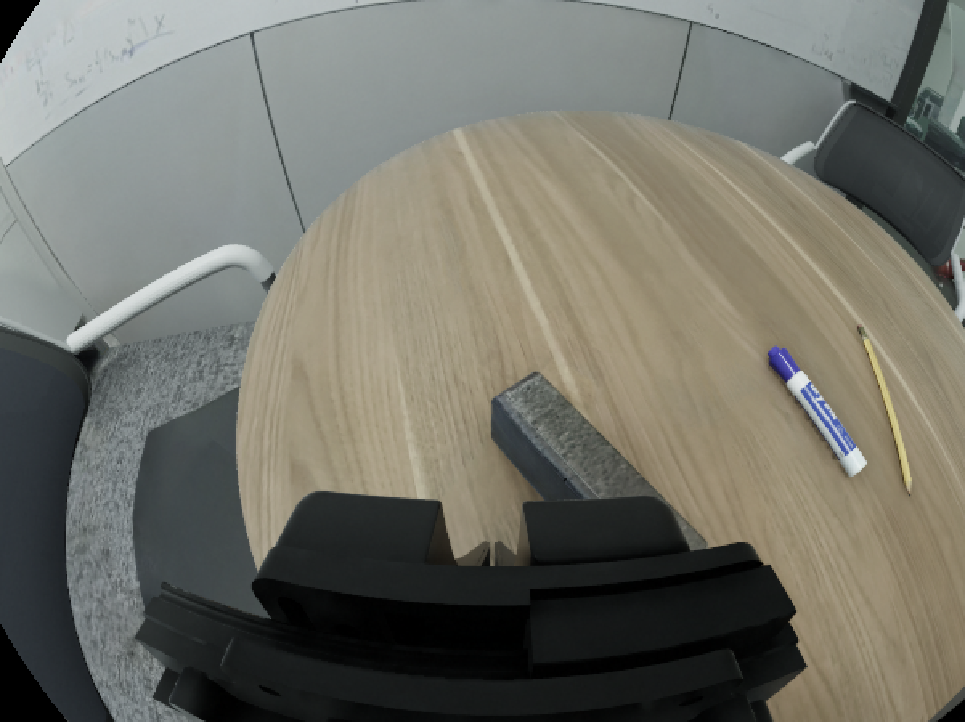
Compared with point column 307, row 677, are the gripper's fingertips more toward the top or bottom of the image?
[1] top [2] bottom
[1] top
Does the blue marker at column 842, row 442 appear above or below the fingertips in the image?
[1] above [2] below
[1] above
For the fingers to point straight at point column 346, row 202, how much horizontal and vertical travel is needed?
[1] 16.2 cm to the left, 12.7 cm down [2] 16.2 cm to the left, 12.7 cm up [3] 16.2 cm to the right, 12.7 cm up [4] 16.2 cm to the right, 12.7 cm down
[2] 16.2 cm to the left, 12.7 cm up
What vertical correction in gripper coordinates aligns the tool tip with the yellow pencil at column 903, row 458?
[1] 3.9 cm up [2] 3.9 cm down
[2] 3.9 cm down
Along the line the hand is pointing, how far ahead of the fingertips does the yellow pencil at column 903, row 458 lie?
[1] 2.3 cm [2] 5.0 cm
[2] 5.0 cm
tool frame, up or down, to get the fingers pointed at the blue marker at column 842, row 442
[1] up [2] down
[2] down
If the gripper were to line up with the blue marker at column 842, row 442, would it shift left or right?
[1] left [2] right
[2] right
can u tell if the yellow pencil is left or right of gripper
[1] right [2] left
[1] right
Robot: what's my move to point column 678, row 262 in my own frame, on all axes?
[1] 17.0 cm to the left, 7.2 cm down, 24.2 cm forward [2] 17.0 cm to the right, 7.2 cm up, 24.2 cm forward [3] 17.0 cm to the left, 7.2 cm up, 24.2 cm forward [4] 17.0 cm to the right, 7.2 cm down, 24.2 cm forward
[2] 17.0 cm to the right, 7.2 cm up, 24.2 cm forward
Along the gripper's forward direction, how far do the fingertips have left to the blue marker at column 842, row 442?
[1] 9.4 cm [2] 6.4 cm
[2] 6.4 cm
